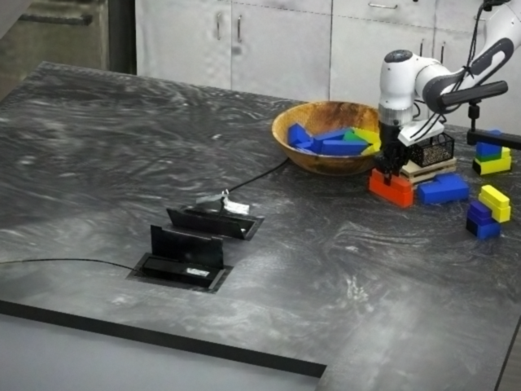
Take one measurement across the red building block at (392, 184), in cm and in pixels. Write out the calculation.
Actual size ≈ 6.6 cm
Edge pixels: (386, 198), (397, 176)
Size in the image = sqrt((397 - 386)^2 + (198 - 176)^2) = 25 px
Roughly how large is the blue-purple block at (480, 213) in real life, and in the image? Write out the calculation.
Actual size ≈ 7.2 cm
Edge pixels: (470, 206), (493, 223)
Size in the image = sqrt((493 - 470)^2 + (223 - 206)^2) = 29 px
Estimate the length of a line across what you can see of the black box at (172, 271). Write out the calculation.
Actual size ≈ 22.8 cm
Edge pixels: (135, 266), (224, 280)
Size in the image = sqrt((224 - 135)^2 + (280 - 266)^2) = 90 px
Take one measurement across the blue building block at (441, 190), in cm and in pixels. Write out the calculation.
Actual size ≈ 13.6 cm
Edge pixels: (419, 194), (469, 187)
Size in the image = sqrt((469 - 419)^2 + (194 - 187)^2) = 50 px
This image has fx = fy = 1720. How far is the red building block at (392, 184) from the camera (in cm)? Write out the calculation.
Depth = focal length * actual size / size in the image = 1720 * 6.6 / 25 = 454.1 cm
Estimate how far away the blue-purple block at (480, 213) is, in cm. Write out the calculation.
Depth = focal length * actual size / size in the image = 1720 * 7.2 / 29 = 427.0 cm
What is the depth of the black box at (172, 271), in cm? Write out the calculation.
Depth = focal length * actual size / size in the image = 1720 * 22.8 / 90 = 435.7 cm
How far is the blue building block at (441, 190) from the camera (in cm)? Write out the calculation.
Depth = focal length * actual size / size in the image = 1720 * 13.6 / 50 = 467.8 cm
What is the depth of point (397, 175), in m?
4.408
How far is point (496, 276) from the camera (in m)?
4.229
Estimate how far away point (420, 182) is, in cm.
465.8
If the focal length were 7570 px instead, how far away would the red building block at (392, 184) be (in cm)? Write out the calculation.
Depth = focal length * actual size / size in the image = 7570 * 6.6 / 25 = 1998.5 cm
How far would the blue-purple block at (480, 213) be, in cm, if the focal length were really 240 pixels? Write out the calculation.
Depth = focal length * actual size / size in the image = 240 * 7.2 / 29 = 59.6 cm
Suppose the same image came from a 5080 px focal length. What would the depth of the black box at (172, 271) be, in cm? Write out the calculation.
Depth = focal length * actual size / size in the image = 5080 * 22.8 / 90 = 1286.9 cm
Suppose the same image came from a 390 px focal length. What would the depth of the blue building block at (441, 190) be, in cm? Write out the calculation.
Depth = focal length * actual size / size in the image = 390 * 13.6 / 50 = 106.1 cm
